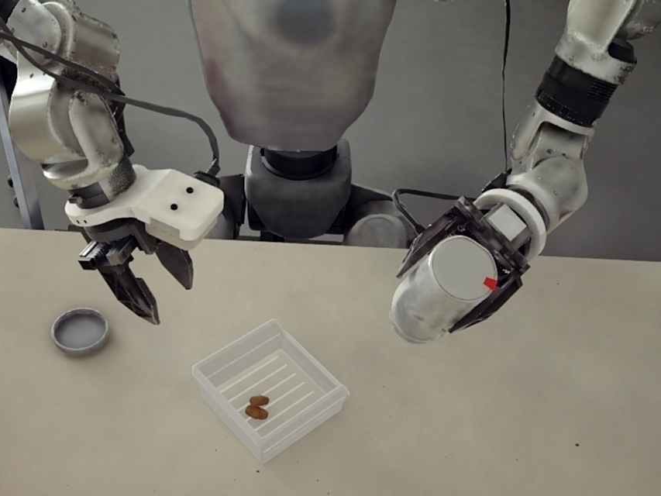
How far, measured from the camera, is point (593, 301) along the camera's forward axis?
0.879m

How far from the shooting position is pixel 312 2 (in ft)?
2.617

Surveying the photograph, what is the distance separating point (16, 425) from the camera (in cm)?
72.7

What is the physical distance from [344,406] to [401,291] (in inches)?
6.16

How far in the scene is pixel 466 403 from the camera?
77.5 centimetres

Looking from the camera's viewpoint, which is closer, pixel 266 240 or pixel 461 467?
pixel 461 467

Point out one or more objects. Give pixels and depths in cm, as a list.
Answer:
- translucent box (265, 372): 78.2 cm
- cylindrical container (412, 319): 65.7 cm

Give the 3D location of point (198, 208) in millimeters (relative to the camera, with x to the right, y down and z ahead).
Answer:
(-93, -28, 603)

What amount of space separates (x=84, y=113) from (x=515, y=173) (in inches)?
13.65

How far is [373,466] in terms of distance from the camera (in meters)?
0.722

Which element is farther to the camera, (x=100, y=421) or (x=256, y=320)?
(x=256, y=320)

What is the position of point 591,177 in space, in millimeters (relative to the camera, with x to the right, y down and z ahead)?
(705, -191, 2292)

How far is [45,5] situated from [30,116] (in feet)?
0.264

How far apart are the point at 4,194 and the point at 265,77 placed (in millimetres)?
1395

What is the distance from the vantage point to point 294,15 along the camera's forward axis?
80.7cm

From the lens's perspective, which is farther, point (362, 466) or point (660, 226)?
point (660, 226)

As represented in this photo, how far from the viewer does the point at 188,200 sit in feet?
1.992

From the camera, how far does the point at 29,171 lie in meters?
1.685
